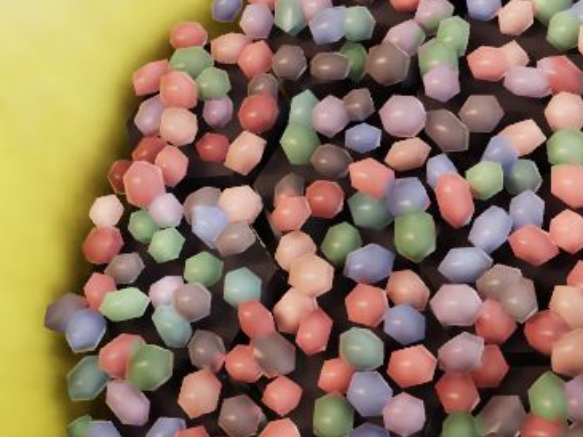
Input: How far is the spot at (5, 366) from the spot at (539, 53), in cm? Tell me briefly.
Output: Around 9.0 centimetres, point to point.
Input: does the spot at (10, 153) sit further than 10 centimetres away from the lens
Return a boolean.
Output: True
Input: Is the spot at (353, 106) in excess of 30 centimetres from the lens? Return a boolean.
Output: False
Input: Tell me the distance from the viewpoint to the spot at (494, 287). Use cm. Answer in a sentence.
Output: I'd estimate 14.6 centimetres.
